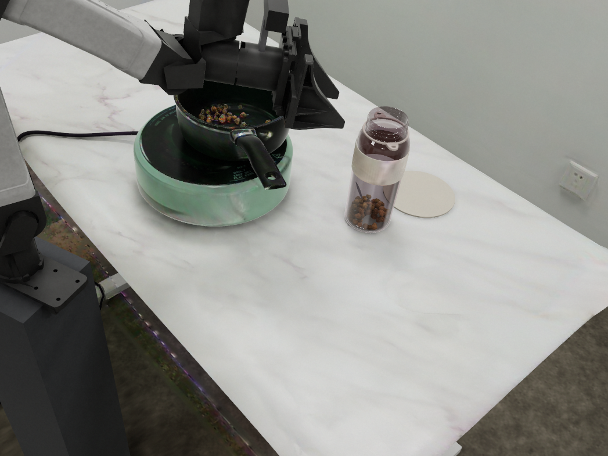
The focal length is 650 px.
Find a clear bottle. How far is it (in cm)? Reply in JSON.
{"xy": [391, 134], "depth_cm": 93.3}
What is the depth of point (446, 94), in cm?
208.7
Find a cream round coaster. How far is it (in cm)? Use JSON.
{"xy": [414, 194], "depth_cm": 113.8}
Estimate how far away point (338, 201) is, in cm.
111.7
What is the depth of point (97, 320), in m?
1.071
